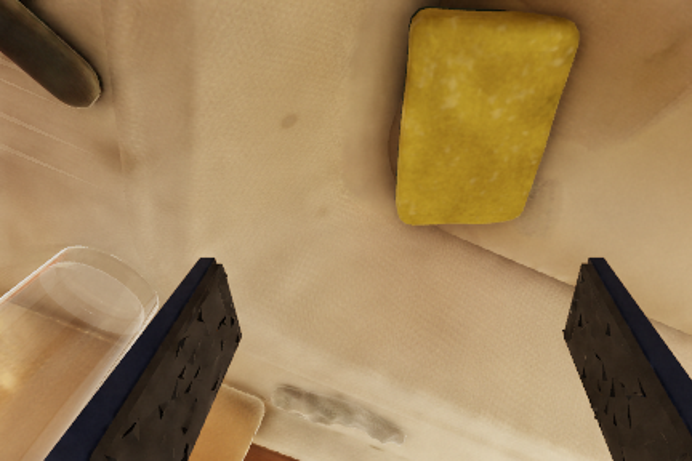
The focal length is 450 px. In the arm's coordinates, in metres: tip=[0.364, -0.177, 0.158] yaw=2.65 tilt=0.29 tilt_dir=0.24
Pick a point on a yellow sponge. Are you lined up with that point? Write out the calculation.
Yellow sponge: pixel (482, 92)
Where the gripper would land: (463, 90)
Offset right in the picture ≈ 0.009 m
Offset up in the picture ≈ -0.001 m
Picture right, in the arm's axes = (cos(yaw), sin(yaw)) = (cos(2.65), sin(2.65)) = (-0.882, 0.472)
Picture up, in the arm's axes = (-sin(yaw), cos(yaw)) = (-0.472, -0.882)
Move = offset right * picture right + offset up * picture up = 0.009 * (-0.882, 0.472) + (-0.001) * (-0.472, -0.882) = (-0.007, 0.005) m
Goal = tip + move = (0.364, -0.177) + (-0.007, 0.005) = (0.357, -0.172) m
Length of the move = sqrt((-0.007)^2 + 0.005^2) = 0.009 m
Lined up (within 0.02 m)? 0.009 < 0.02, so yes
